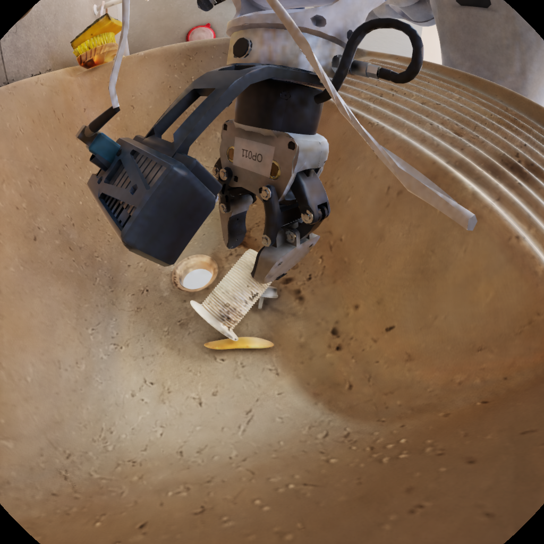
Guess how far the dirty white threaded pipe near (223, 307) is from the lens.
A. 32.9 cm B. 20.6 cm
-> B. 20.6 cm
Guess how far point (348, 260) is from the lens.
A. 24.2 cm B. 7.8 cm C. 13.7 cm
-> A. 24.2 cm
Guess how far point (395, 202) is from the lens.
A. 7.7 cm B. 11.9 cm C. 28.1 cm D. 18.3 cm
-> D. 18.3 cm
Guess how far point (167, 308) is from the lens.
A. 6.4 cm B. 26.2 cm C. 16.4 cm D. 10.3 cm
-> B. 26.2 cm
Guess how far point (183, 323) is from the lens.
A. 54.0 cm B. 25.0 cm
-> B. 25.0 cm
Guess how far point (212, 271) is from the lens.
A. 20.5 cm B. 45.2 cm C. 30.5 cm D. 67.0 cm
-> C. 30.5 cm
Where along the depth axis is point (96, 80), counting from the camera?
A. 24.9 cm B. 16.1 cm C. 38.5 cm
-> A. 24.9 cm
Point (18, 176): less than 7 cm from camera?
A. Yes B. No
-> B. No
